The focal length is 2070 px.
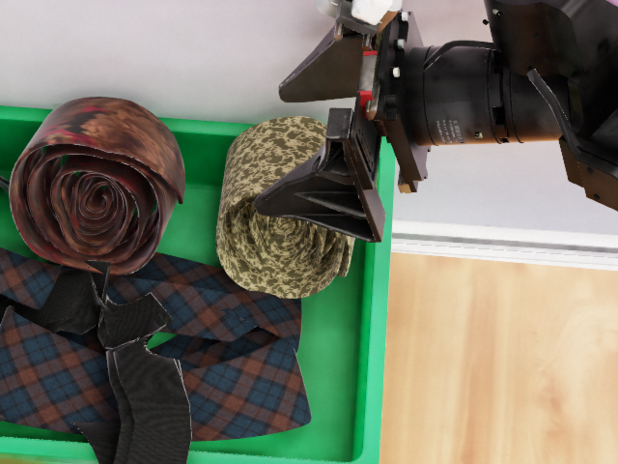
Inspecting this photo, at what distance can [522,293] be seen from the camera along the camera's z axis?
1397mm

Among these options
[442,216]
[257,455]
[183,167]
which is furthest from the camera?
[442,216]

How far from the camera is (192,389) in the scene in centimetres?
131.6

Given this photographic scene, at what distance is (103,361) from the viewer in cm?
132.5

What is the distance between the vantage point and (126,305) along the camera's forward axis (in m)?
1.33

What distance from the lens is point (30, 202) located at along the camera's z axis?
4.375 ft

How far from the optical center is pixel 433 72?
116.3cm

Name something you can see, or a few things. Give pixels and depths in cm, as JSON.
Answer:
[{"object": "dark brown rolled tie", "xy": [59, 215], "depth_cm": 134.3}]

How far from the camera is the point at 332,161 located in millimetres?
1162

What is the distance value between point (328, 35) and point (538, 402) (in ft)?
0.96

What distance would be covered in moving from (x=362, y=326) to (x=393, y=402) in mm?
54

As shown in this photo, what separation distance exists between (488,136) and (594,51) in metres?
0.09

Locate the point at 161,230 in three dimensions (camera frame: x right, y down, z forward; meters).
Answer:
(-0.094, -0.001, 1.322)

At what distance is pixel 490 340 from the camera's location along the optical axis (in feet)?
4.53

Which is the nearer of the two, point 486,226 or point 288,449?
point 288,449

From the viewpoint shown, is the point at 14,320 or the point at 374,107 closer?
the point at 374,107

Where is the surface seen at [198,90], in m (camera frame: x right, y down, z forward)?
(-0.072, -0.092, 1.355)

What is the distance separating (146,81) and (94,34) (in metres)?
0.06
